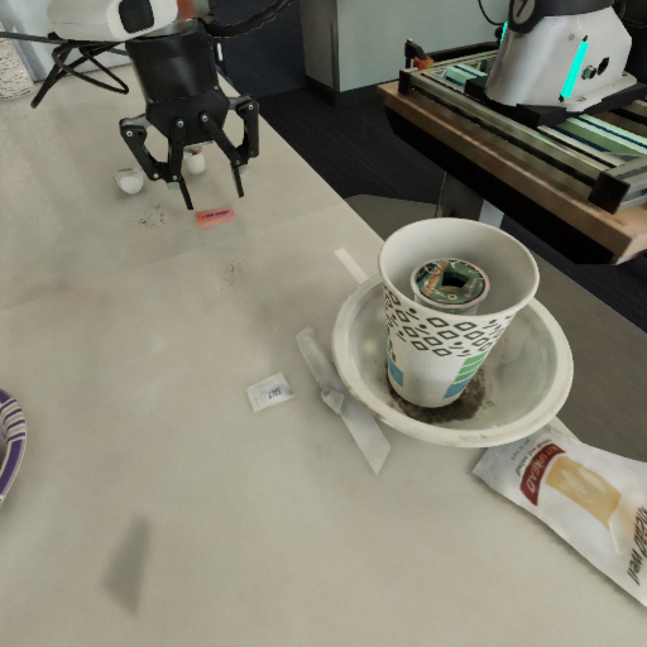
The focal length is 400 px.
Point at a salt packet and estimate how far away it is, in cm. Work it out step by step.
Pixel: (274, 392)
Edges: (250, 402), (287, 383)
Apparent span = √((287 - 250)² + (402 - 383)²) = 42 px
Real span ≈ 3.3 cm
Distance = focal length × real span / apparent span = 400 × 3.3 / 42 = 31.4 cm
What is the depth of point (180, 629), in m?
0.218
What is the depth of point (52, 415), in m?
0.315
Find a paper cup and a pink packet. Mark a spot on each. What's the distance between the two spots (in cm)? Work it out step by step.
Paper cup: pixel (435, 378), depth ≈ 25.6 cm
Pink packet: pixel (224, 216), depth ≈ 48.7 cm
Gap in the image plane ≈ 25.6 cm
Depth gap = 48.7 - 25.6 = 23.1 cm
Total distance = √(gap in the image plane² + depth gap²) = √(25.6² + 23.1²) = 34.5 cm
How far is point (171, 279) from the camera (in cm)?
41.7
